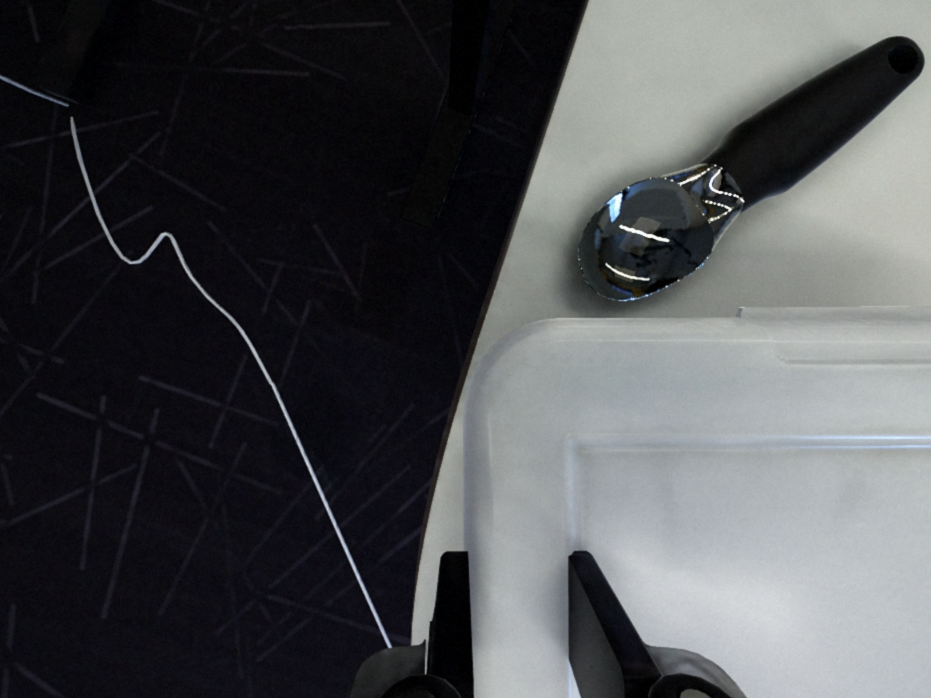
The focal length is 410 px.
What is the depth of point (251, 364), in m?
0.90
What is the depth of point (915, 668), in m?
0.09
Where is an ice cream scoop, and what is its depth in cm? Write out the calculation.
Pixel: (674, 207)
Edges: (583, 275), (918, 76)
Size in the image = √((918 − 583)² + (275 − 76)²) = 390 px
Actual size ≈ 17.0 cm
Depth = focal length × actual size / size in the image = 410 × 17.0 / 390 = 17.9 cm
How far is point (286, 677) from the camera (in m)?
0.86
